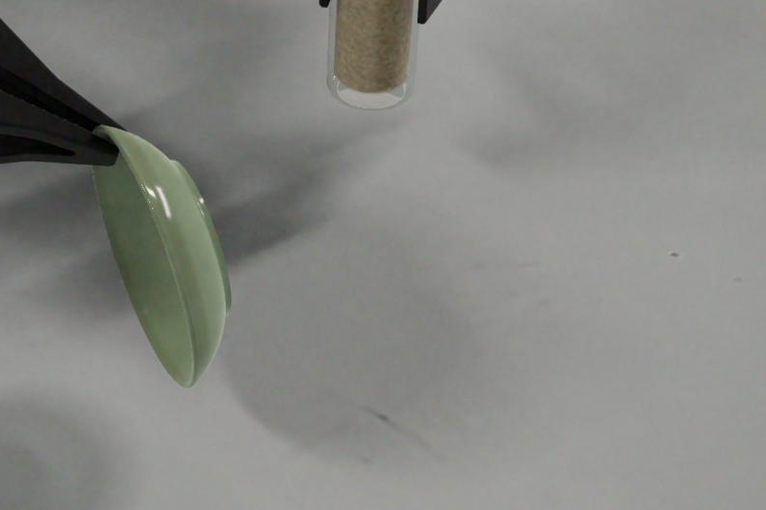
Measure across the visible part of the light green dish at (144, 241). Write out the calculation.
True size ≈ 8.8 cm
Edge pixels: (127, 131), (207, 369)
Size in the image = sqrt((207 - 127)^2 + (369 - 131)^2) = 251 px
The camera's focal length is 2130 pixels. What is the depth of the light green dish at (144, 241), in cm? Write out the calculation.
Depth = focal length * true size / size in the image = 2130 * 8.8 / 251 = 74.7 cm
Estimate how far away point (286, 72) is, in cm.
102.3
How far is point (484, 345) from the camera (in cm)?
86.1
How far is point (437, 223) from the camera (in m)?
0.928
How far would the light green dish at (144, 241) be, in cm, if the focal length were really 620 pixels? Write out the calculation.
Depth = focal length * true size / size in the image = 620 * 8.8 / 251 = 21.7 cm
